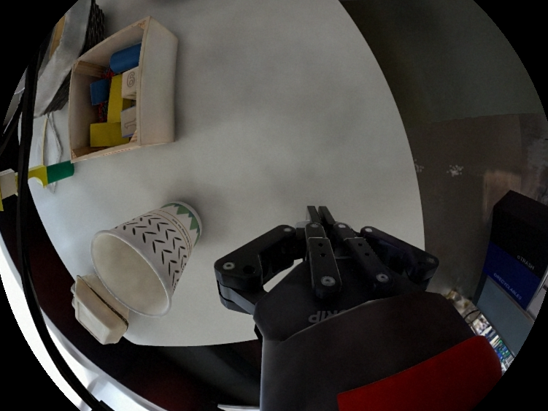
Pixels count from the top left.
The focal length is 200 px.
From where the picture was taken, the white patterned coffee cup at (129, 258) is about 0.164 m away.
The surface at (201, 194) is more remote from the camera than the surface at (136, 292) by 0.063 m.
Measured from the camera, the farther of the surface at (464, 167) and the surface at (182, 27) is the surface at (464, 167).
